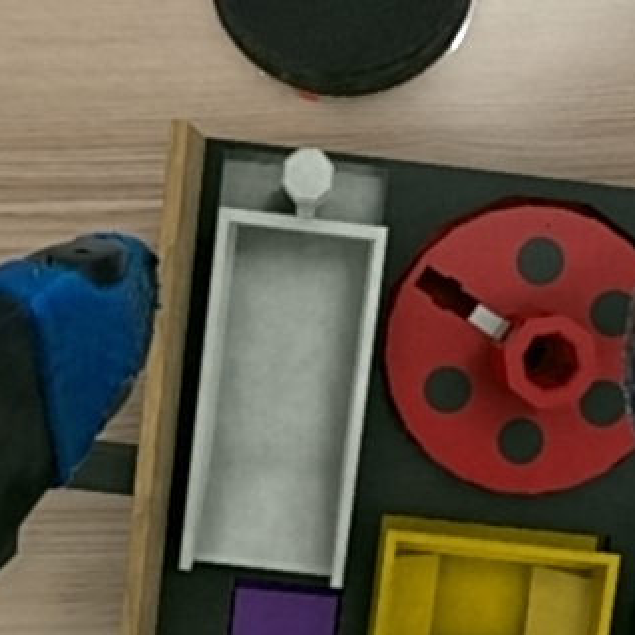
Q: I want to know how far the flywheel at pixel (580,389) is from the hopper at pixel (580,612).
A: approx. 0.067 metres
Q: How far into the scene is the flywheel at pixel (580,389), counting from the camera?
A: approx. 0.192 metres
Q: Identify the one closer to the camera: the pan at pixel (277,405) or the point at (154,136).
A: the pan at pixel (277,405)
Q: How much is the distance from the pan at pixel (277,405) to the point at (506,550)?
A: approx. 0.071 metres
Q: The point at (202,82) further away than the hopper at pixel (580,612)?
A: yep
Q: What distance separates the point at (329,570) from the camera?
A: approx. 0.210 metres
